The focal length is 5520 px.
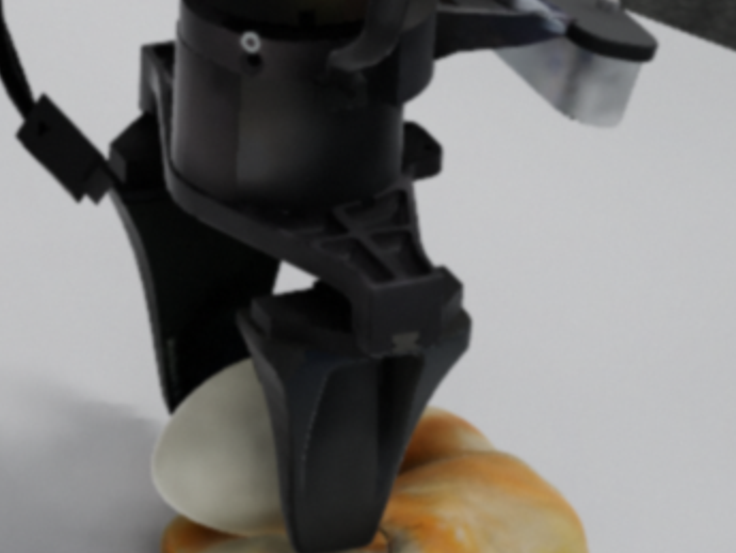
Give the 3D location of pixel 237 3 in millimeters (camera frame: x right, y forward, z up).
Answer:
(-31, 1331, 66)

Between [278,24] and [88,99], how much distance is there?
0.921 ft

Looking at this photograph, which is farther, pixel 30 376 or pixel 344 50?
pixel 30 376

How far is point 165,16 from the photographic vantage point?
5.464ft

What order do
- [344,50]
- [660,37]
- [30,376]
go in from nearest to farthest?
[344,50], [30,376], [660,37]

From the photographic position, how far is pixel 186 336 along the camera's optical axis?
4.693ft

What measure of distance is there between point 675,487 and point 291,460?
190 mm

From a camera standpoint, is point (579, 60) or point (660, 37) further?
point (660, 37)

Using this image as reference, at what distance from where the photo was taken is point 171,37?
1.655 meters

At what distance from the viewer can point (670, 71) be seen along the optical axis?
1.719 metres

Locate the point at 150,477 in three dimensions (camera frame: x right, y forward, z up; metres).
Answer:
(-0.057, 1.456, -0.053)

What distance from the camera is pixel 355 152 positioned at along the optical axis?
1.350m

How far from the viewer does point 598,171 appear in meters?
1.655

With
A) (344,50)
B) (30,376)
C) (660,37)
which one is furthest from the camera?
(660,37)

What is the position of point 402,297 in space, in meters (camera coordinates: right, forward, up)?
(0.008, 1.319, -0.005)

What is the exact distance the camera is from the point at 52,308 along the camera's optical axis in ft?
4.963

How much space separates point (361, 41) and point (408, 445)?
16.5 centimetres

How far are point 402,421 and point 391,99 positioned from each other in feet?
0.268

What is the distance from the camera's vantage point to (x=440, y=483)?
55.39 inches

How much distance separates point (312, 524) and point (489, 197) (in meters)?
0.268

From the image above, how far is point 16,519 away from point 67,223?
15.0 centimetres

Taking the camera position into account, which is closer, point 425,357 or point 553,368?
point 425,357

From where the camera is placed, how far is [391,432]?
1.371 m
